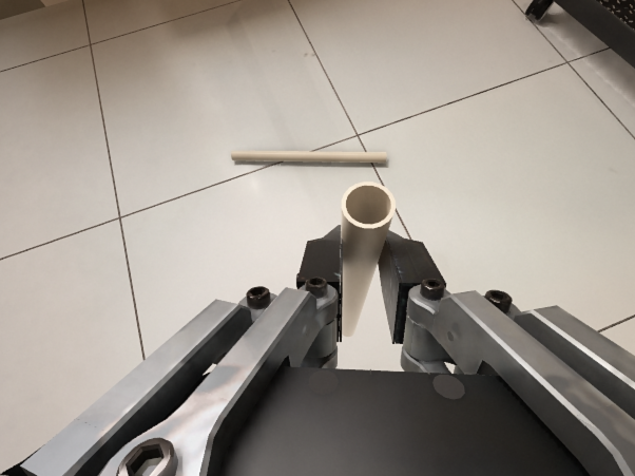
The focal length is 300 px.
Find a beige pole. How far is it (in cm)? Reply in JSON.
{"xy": [381, 158], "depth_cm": 47.6}
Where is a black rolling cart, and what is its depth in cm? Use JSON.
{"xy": [597, 13], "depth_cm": 48.2}
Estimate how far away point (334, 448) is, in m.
0.038
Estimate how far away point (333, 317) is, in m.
0.071
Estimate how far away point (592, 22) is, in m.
0.492
